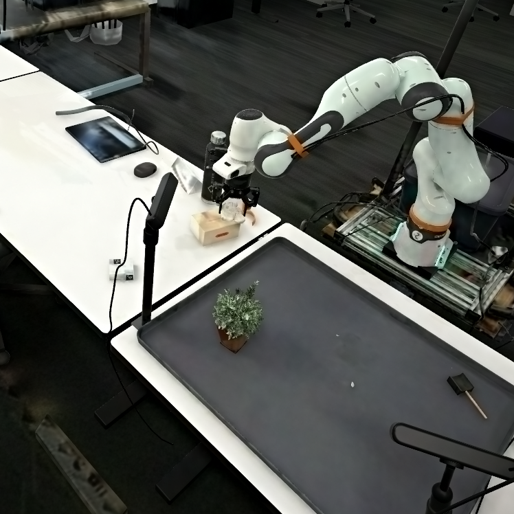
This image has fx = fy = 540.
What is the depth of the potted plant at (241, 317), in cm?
130.5
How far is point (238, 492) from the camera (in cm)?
179.0
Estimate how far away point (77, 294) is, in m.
1.526
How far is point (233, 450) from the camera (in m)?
1.186
